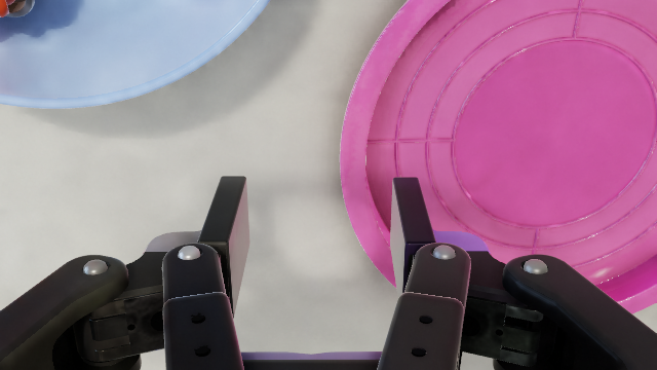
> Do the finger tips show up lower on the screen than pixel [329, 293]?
No.
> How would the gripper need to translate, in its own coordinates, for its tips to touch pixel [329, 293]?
0.3cm right, then 8.5cm down, then 8.8cm forward.
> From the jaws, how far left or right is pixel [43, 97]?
7.5cm left.
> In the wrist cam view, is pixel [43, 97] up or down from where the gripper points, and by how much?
3.3cm up.
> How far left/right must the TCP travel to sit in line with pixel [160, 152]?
6.5cm left.
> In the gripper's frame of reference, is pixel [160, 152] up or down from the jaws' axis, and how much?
1.3cm down.
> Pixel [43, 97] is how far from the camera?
18.1cm.
